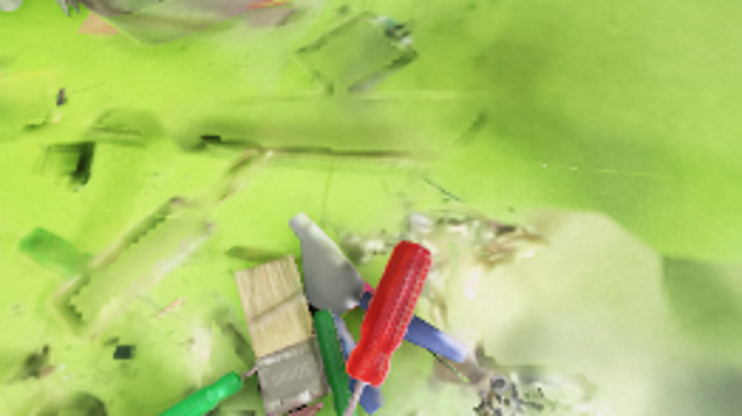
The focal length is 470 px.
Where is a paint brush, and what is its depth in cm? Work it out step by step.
Pixel: (293, 346)
Opposite edges: (261, 387), (325, 372)
Apparent size = √((325 - 261)² + (387 - 372)²) = 66 px
Actual size ≈ 5.0 cm
Distance from the camera = focal length · actual size / apparent size = 470 · 5.0 / 66 = 35.6 cm
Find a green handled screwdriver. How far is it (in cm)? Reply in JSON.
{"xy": [196, 400], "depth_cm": 34.7}
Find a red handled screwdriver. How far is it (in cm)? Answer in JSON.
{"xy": [409, 284], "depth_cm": 33.8}
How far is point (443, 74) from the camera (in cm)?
50.1
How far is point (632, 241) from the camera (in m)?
0.416
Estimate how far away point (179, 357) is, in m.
0.380
